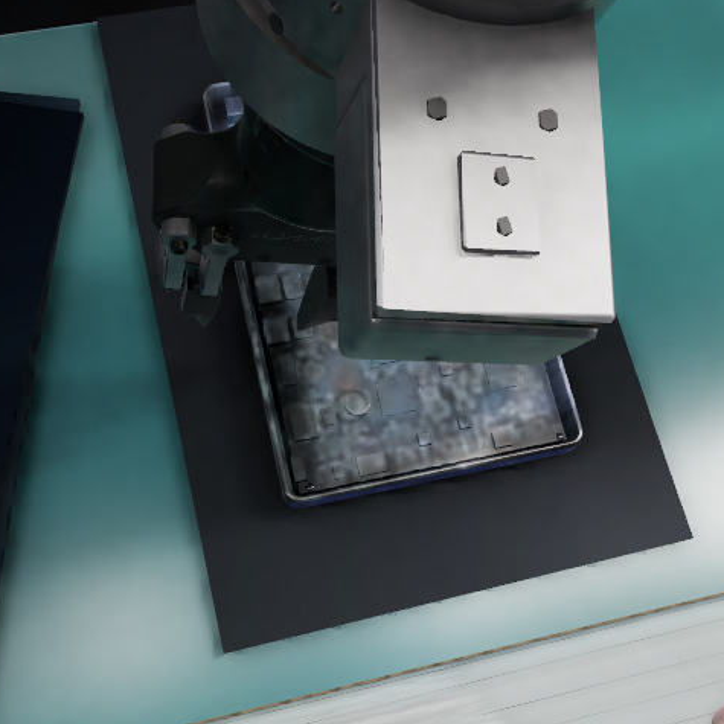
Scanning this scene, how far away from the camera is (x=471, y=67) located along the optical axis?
148 mm

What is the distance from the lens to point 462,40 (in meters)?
0.148

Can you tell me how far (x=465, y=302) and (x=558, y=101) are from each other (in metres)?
0.038

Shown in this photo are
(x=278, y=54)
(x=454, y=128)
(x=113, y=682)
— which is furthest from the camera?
(x=113, y=682)

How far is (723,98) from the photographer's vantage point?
0.512 metres

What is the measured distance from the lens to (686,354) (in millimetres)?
460

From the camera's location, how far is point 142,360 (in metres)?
0.431

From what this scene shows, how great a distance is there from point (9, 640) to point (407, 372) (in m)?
0.209

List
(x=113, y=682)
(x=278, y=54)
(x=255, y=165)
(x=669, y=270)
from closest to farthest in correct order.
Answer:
(x=278, y=54), (x=255, y=165), (x=113, y=682), (x=669, y=270)

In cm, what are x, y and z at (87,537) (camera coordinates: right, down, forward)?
(-12.1, 7.7, 40.2)

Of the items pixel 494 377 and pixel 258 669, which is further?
pixel 494 377

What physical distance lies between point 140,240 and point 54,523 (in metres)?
0.140

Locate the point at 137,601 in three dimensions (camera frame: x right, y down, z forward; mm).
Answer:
(-97, 104, 395)

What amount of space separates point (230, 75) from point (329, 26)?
4.0cm

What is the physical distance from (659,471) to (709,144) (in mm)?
186

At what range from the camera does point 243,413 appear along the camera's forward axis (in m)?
0.423

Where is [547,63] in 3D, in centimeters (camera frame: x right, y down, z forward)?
(3.0, -4.8, 15.2)

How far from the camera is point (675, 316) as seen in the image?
0.466 meters

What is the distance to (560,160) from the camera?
148 millimetres

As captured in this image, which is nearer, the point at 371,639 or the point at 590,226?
the point at 590,226

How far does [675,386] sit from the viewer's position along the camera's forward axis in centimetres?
45.4
